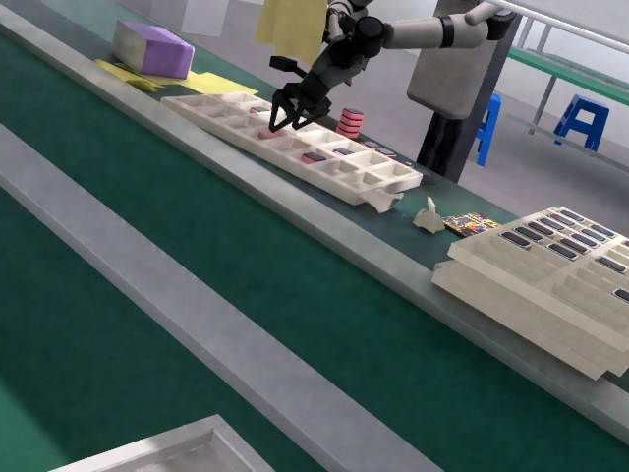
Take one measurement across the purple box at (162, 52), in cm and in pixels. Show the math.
Real span ≈ 20.9 cm
Edge pixels: (112, 43), (192, 58)
Span in pixels = √((192 − 112)² + (58 − 43)²) = 81 px
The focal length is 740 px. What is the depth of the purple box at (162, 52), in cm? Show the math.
Depth = focal length × real span ÷ span in pixels = 740 × 20.9 ÷ 81 = 190.9 cm
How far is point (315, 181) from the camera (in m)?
1.426
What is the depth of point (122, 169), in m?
1.212
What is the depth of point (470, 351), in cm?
101.7
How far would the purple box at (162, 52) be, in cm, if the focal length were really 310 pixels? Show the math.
Depth = focal length × real span ÷ span in pixels = 310 × 20.9 ÷ 81 = 80.0 cm
